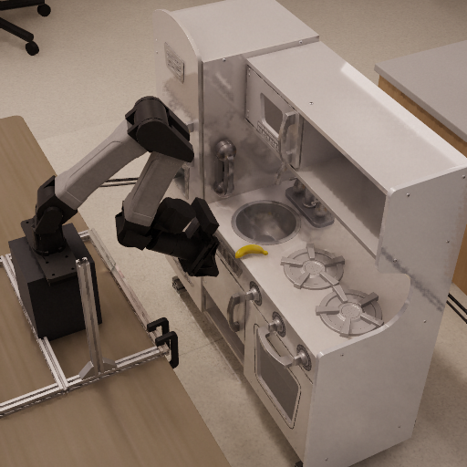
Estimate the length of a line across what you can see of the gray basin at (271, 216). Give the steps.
Physical size ≈ 15.9 cm
Edge pixels: (230, 222), (300, 222)
Size in pixels = 300 − 230 = 70 px
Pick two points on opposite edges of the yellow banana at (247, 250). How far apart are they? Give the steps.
Physical size ≈ 6.0 cm
Edge pixels: (236, 252), (263, 249)
Size in pixels = √((263 − 236)² + (252 − 249)²) = 27 px
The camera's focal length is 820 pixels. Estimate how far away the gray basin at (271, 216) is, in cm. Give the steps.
Distance = focal length × physical size / size in pixels = 820 × 15.9 / 70 = 186.3 cm
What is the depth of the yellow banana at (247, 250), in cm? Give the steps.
Distance = focal length × physical size / size in pixels = 820 × 6.0 / 27 = 182.2 cm
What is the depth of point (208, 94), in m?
1.73
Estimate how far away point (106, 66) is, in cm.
334.8
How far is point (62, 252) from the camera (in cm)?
165.8
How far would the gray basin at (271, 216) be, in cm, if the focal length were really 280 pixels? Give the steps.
Distance = focal length × physical size / size in pixels = 280 × 15.9 / 70 = 63.6 cm
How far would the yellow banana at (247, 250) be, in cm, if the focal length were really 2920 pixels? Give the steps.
Distance = focal length × physical size / size in pixels = 2920 × 6.0 / 27 = 648.9 cm
